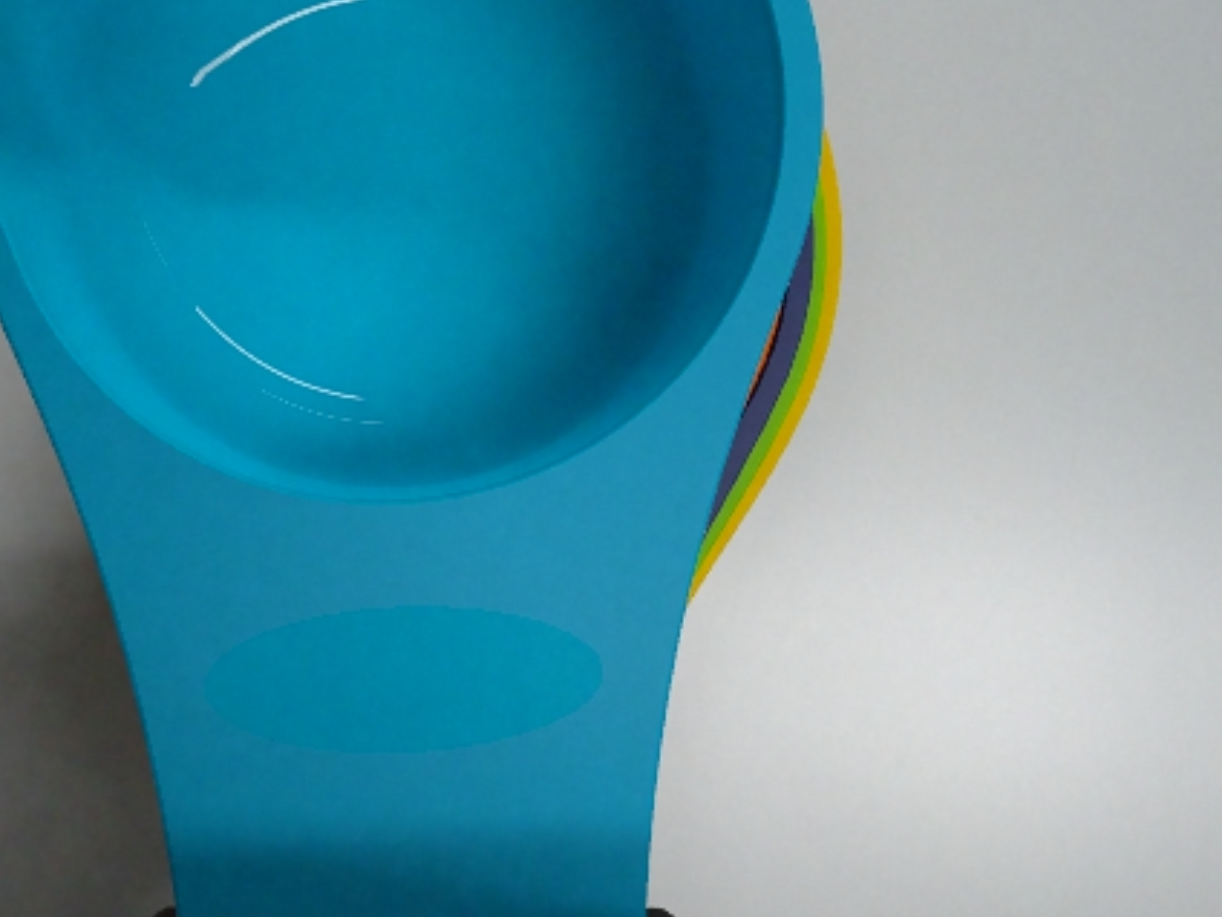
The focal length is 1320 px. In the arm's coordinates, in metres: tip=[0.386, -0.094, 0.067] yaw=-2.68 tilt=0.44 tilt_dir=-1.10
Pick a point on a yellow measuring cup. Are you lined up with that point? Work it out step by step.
Yellow measuring cup: at (834, 211)
Going straight down, the gripper lands at: (417, 887)
Gap right in the image: about 0.043 m
Gap up in the image: about 0.067 m
Image right, in the arm's axes = (cos(yaw), sin(yaw)) = (cos(-2.68), sin(-2.68)) = (-0.895, -0.445)
Image up, in the arm's axes = (-sin(yaw), cos(yaw)) = (0.445, -0.895)
Move = gap right * image right + gap up * image up = 0.043 * (-0.895, -0.445) + 0.067 * (0.445, -0.895) = (-0.009, -0.079) m
New position = tip + move = (0.386, -0.094) + (-0.009, -0.079) = (0.377, -0.173) m
Length of the move = sqrt((-0.009)^2 + (-0.079)^2) = 0.080 m
Lined up (within 0.02 m)? 0.080 >= 0.02, so no
